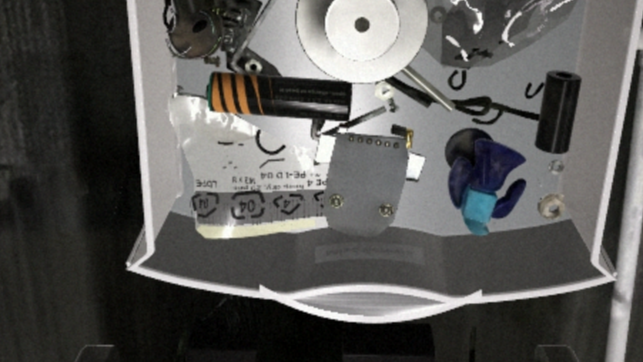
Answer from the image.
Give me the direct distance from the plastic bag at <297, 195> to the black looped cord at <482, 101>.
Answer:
~7.5 centimeters
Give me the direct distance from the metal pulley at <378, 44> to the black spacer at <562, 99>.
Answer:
~6.7 centimeters
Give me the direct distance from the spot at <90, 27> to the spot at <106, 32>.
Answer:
~2.4 centimeters
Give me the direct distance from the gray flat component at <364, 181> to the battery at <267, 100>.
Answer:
~4.5 centimeters
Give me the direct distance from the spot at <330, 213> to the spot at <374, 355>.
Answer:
~100.5 centimeters
